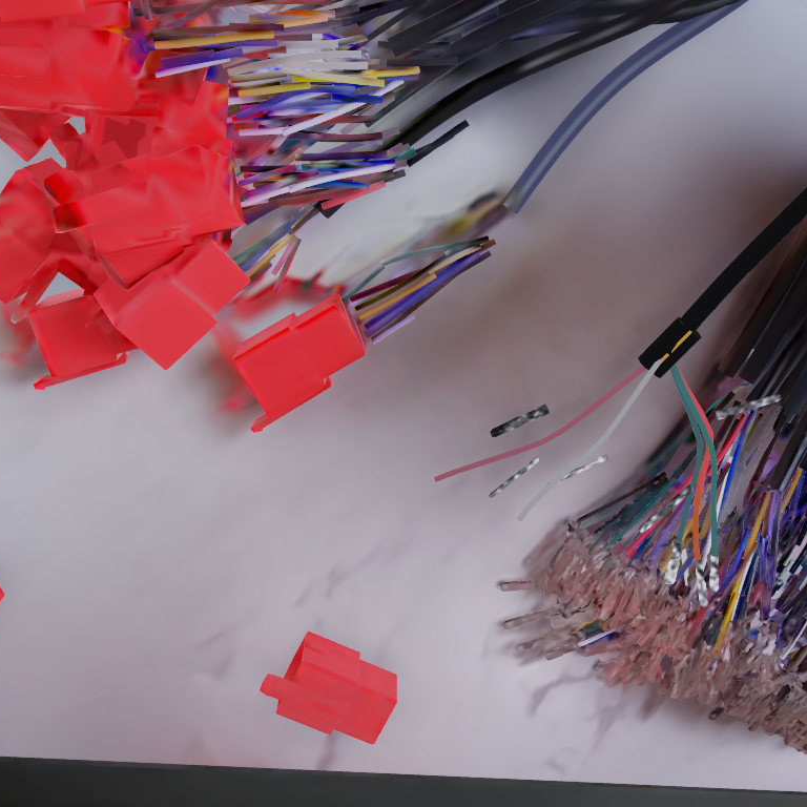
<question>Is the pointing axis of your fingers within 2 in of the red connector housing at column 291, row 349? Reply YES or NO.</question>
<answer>NO.</answer>
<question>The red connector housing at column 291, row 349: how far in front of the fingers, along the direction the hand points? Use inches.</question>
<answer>The red connector housing at column 291, row 349 is 5.6 in ahead.</answer>
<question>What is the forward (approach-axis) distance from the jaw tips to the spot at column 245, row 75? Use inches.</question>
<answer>Something like 5.9 in.</answer>
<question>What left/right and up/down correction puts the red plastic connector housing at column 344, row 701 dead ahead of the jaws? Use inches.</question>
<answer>Shift 1.5 in to the left and 7.2 in down.</answer>
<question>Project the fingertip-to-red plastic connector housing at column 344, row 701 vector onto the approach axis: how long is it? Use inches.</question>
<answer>5.0 in.</answer>
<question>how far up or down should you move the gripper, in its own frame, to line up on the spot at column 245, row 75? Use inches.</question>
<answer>The gripper's vertical error to the spot at column 245, row 75, expressed in its own frame, is 1.0 in down.</answer>
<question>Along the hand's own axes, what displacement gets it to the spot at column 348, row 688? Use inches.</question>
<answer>The fingertips will meet the spot at column 348, row 688 after a gripper-frame move of 1.5 in to the left, 7.1 in down and 5.1 in forward.</answer>
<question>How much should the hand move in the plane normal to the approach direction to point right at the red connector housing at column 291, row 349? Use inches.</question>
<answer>The sideways and vertical offset from the gripper's axis to the red connector housing at column 291, row 349 is 1.9 in to the left and 3.4 in down.</answer>
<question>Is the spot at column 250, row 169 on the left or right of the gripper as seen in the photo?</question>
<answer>Left, I think.</answer>
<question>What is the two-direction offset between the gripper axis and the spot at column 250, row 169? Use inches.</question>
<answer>The in-plane displacement from the gripper axis to the spot at column 250, row 169 amounts to 2.1 in to the left and 1.7 in down.</answer>
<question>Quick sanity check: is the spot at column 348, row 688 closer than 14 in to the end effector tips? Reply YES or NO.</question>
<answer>YES.</answer>
